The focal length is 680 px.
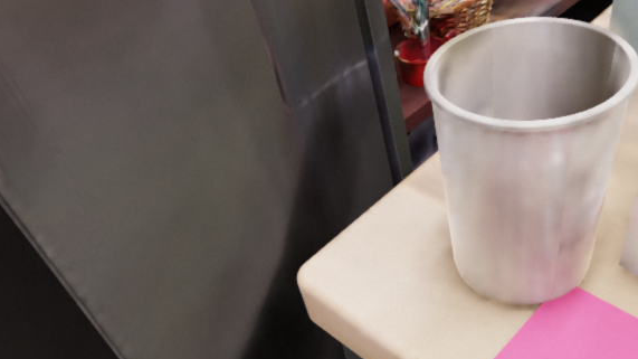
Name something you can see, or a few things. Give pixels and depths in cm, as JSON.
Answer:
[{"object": "drinking cup", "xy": [537, 172], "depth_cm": 27.5}]

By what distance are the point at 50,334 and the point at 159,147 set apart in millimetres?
770

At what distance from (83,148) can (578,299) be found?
36.7cm

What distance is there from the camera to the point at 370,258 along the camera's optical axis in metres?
0.384

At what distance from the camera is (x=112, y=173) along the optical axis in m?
0.546

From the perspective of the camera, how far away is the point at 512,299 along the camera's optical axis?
333 mm

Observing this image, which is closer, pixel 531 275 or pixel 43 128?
pixel 531 275

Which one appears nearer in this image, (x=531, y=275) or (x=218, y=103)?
(x=531, y=275)

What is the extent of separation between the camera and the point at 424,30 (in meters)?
0.870

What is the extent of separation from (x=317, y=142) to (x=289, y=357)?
0.268 meters

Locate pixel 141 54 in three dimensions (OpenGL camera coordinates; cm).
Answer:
(-13.4, 9.5, -53.2)

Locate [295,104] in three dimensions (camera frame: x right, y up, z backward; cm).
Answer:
(-2.2, 7.5, -68.2)

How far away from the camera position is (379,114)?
79.9 cm

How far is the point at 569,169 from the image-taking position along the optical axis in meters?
0.274

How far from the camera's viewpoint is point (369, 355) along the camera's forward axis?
366 mm

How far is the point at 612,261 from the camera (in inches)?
13.63

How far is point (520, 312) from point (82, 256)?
0.357m

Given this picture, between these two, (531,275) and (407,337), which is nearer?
(531,275)
